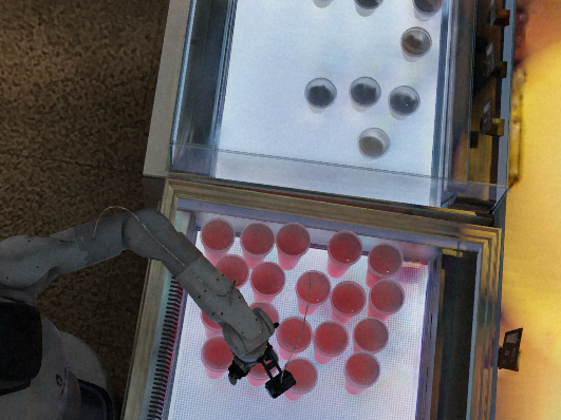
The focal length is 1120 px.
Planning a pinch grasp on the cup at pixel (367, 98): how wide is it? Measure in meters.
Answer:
0.10
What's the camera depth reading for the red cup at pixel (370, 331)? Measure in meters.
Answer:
2.80
